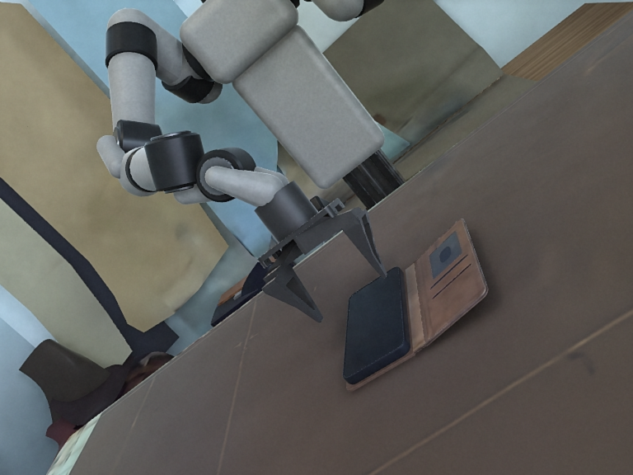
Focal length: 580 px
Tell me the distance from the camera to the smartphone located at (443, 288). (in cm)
The smartphone located at (443, 288) sits about 59.9 centimetres away.
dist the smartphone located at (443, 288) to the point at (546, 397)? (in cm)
It comes to 20.0 centimetres.
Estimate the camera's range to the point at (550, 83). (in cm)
Depth: 87.3 centimetres.
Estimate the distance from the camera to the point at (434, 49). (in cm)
That's 176.0 centimetres.
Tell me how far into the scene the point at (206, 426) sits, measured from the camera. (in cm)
The point at (206, 426) sits about 76.1 centimetres away.
